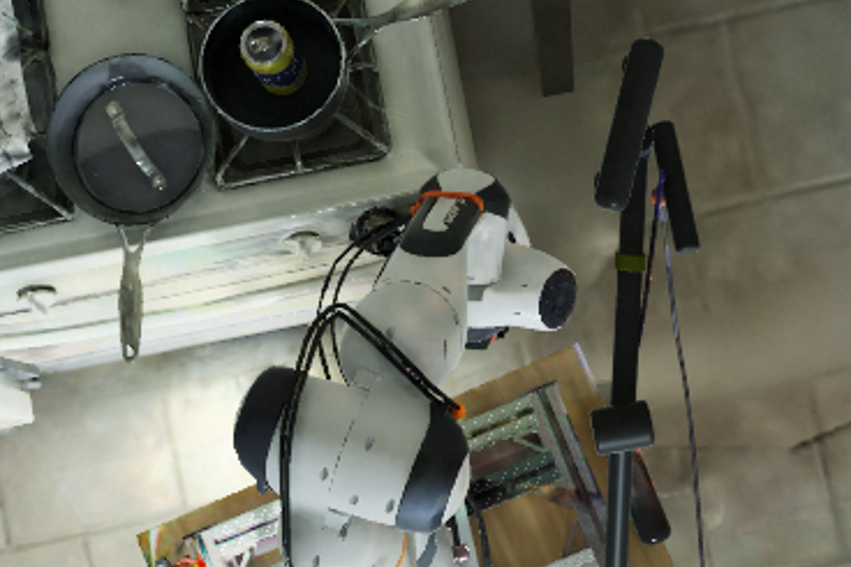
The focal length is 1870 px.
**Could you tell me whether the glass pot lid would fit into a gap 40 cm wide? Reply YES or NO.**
YES

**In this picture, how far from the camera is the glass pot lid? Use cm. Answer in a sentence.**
In camera coordinates, the glass pot lid has a depth of 225 cm.

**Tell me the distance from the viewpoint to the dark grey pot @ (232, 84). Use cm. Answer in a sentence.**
From the viewpoint of this photo, the dark grey pot @ (232, 84) is 223 cm away.

